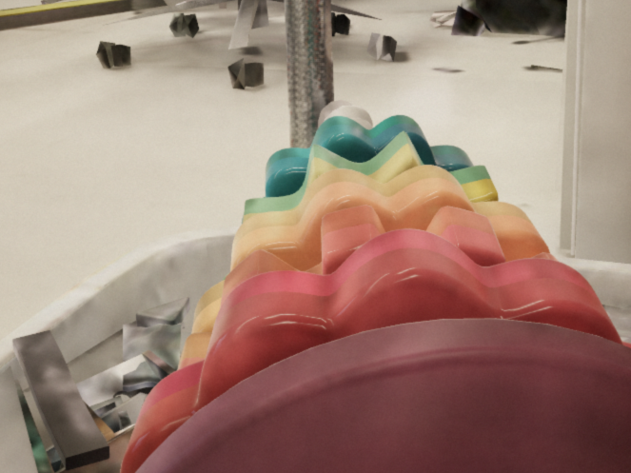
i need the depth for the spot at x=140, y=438 About 24 centimeters.
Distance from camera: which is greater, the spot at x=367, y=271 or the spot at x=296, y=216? The spot at x=296, y=216.
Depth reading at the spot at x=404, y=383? About 19 centimeters.
